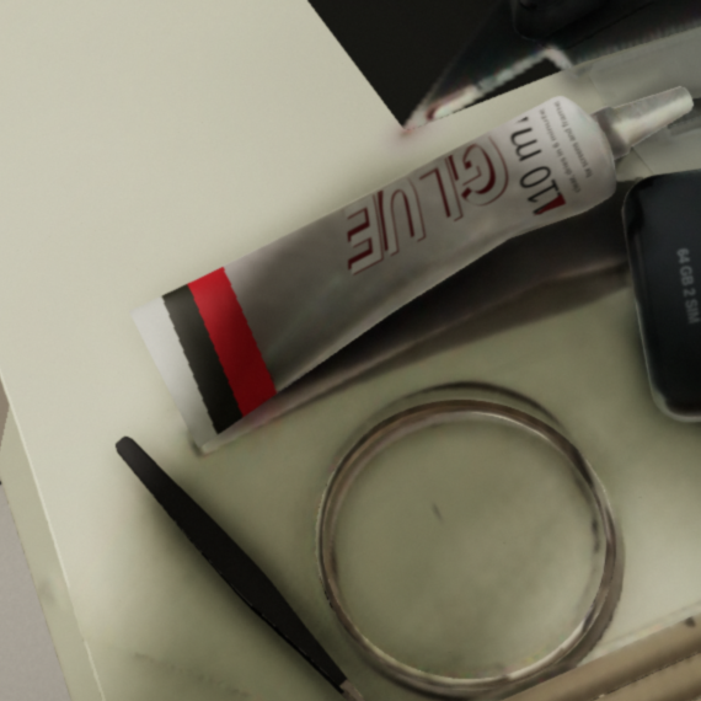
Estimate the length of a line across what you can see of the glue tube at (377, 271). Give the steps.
True span ≈ 16.7 cm
Edges: (163, 379), (657, 131)
Span in the image = sqrt((657 - 163)^2 + (379 - 131)^2) = 553 px
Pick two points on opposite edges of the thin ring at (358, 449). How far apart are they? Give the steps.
True span ≈ 8.5 cm
Edges: (419, 681), (510, 407)
Span in the image = sqrt((510 - 419)^2 + (681 - 407)^2) = 289 px
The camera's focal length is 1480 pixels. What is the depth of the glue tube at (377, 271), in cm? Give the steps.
Distance = focal length * true span / span in the image = 1480 * 16.7 / 553 = 44.7 cm
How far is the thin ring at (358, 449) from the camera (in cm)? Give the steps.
Distance = focal length * true span / span in the image = 1480 * 8.5 / 289 = 43.5 cm
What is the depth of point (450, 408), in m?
0.436
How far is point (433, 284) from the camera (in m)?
0.445
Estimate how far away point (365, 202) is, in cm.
44.9
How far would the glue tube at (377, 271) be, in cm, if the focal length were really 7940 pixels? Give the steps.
Distance = focal length * true span / span in the image = 7940 * 16.7 / 553 = 239.8 cm
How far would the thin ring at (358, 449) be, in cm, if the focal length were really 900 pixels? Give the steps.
Distance = focal length * true span / span in the image = 900 * 8.5 / 289 = 26.5 cm
